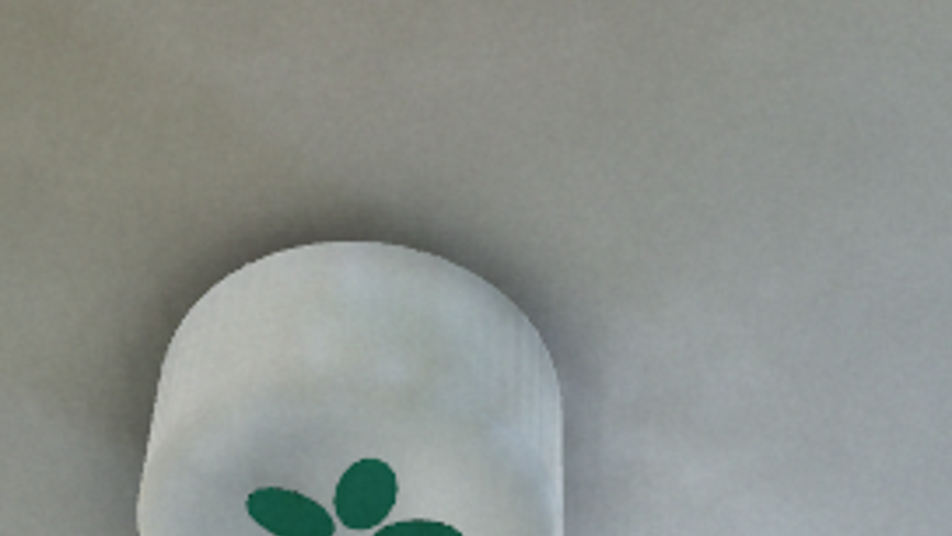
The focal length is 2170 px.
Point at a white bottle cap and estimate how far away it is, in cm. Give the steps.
Position in the image: (379, 481)
Edge pixels: (143, 464), (560, 464)
Apparent size = 560 - 143 = 417 px
True size ~ 2.8 cm
Distance from the camera = focal length * true size / apparent size = 2170 * 2.8 / 417 = 14.6 cm
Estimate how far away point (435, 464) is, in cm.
14.5
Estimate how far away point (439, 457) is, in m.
0.145
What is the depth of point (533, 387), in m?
0.151
